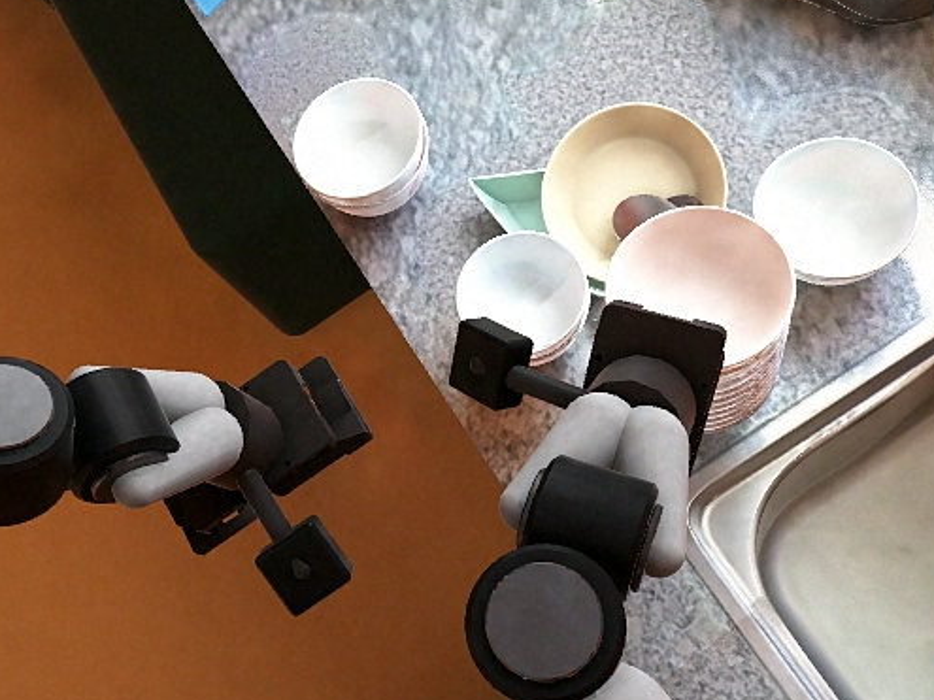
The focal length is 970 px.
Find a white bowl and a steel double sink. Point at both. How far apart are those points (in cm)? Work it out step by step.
White bowl: pixel (816, 187), depth ~ 78.9 cm
Steel double sink: pixel (719, 517), depth ~ 77.5 cm
Difference in the image plane ~ 27.9 cm
Depth difference = 78.9 - 77.5 = 1.4 cm
Total distance = sqrt(difference in the image plane**2 + depth difference**2) = sqrt(27.9**2 + 1.4**2) = 27.9 cm
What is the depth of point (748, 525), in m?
0.768
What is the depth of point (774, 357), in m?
0.631
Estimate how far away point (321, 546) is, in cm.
54.7
